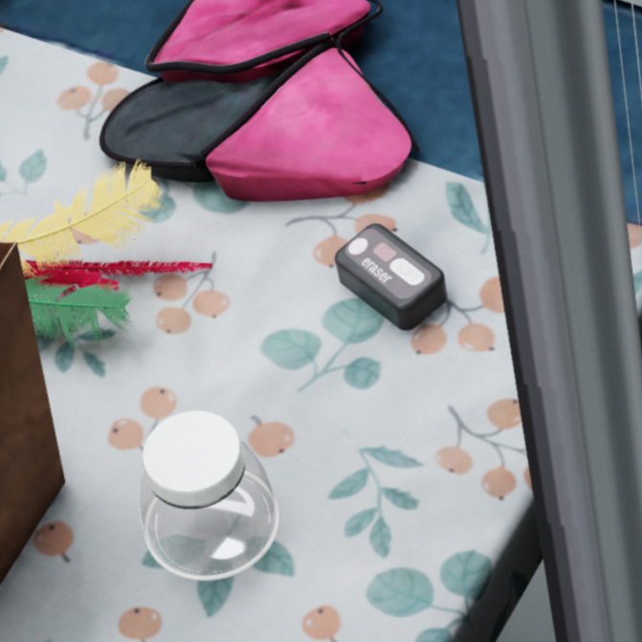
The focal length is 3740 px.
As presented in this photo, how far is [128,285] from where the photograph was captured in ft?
7.083

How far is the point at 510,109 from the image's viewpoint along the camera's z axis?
1.273 metres

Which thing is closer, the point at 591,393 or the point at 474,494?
the point at 591,393

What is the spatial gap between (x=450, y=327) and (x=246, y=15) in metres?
0.247

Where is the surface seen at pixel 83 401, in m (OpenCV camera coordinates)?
(-0.134, 0.045, 2.114)

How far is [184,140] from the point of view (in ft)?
7.158

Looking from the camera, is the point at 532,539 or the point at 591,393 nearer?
the point at 591,393

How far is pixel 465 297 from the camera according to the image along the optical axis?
6.957ft

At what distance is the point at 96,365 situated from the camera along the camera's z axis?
212.7 centimetres

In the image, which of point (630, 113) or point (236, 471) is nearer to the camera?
point (236, 471)

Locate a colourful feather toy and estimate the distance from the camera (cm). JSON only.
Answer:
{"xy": [93, 292], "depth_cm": 211.7}

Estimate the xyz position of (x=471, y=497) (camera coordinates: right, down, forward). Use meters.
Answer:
(0.082, 0.096, 2.038)

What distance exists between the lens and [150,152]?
218.7 cm

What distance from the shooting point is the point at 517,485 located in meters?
2.039

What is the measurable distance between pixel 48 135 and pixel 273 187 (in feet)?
0.511

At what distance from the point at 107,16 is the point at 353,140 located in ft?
0.692

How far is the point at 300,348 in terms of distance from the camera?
2.115 m

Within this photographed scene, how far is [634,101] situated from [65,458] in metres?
0.398
